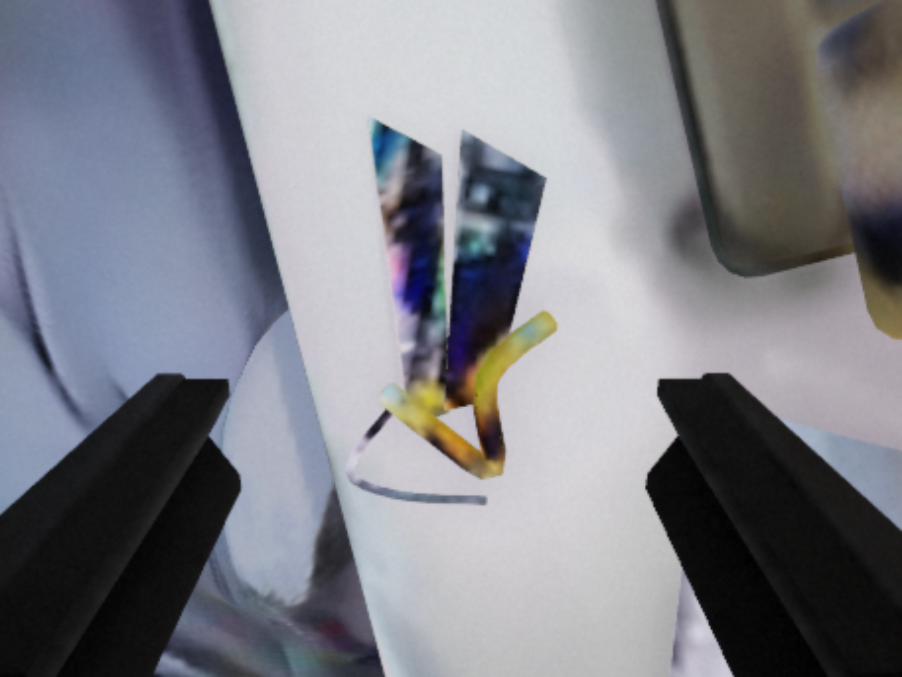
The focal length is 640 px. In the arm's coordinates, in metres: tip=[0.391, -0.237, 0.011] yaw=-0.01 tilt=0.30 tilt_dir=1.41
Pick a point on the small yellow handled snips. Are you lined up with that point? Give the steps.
Small yellow handled snips: at (443, 368)
Spot straight below the gripper: (435, 356)
Gap right in the picture ≈ 0.002 m
Gap up in the picture ≈ -0.003 m
Picture right, in the arm's axes = (cos(yaw), sin(yaw)) = (cos(-0.01), sin(-0.01)) = (1.000, -0.010)
Picture up, in the arm's axes = (-sin(yaw), cos(yaw)) = (0.010, 1.000)
Move = gap right × picture right + gap up × picture up = 0.002 × (1.000, -0.010) + (-0.003) × (0.010, 1.000) = (0.002, -0.003) m
New position = tip + move = (0.391, -0.237) + (0.002, -0.003) = (0.393, -0.240) m
Length of the move = √(0.002² + (-0.003)²) = 0.004 m
Lined up (within 0.02 m)? 0.004 < 0.02, so yes
